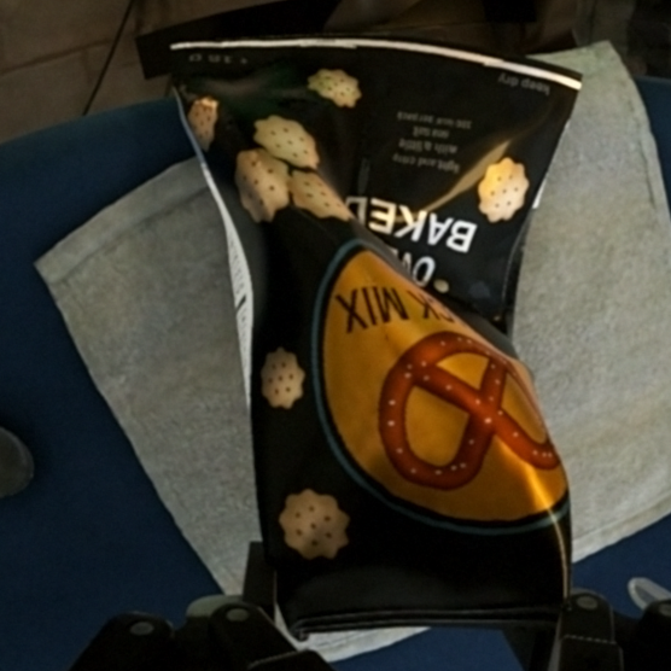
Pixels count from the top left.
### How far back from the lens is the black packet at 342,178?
The black packet at 342,178 lies at roughly 162 mm from the camera.

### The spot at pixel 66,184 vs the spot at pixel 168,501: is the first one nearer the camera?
yes

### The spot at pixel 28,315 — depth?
The range from the camera to the spot at pixel 28,315 is 210 mm.

